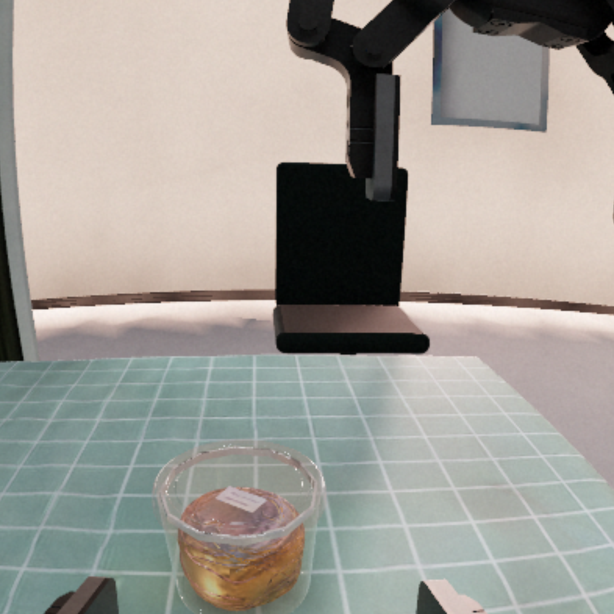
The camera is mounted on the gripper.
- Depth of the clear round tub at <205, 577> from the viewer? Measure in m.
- 0.212 meters.
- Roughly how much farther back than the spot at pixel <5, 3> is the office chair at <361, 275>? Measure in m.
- 0.838 meters.
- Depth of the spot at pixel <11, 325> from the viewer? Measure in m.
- 1.039 meters.
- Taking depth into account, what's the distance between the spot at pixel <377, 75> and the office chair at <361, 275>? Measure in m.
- 1.588 meters.
